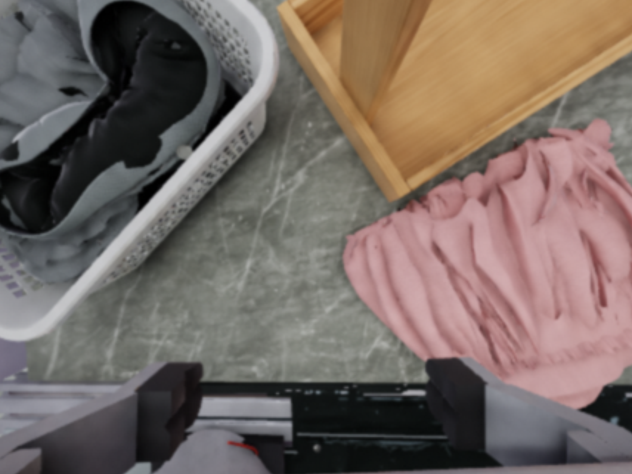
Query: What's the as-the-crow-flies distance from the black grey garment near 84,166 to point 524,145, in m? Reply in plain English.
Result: ~0.430 m
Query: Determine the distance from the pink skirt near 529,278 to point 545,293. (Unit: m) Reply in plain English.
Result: I get 0.019 m.
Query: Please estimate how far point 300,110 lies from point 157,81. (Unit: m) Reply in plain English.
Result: approx 0.145 m
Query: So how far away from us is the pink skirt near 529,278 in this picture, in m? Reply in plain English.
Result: Depth: 0.243 m.
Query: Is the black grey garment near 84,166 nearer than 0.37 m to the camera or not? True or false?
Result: true
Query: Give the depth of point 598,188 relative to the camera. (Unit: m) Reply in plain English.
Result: Approximately 0.231 m.
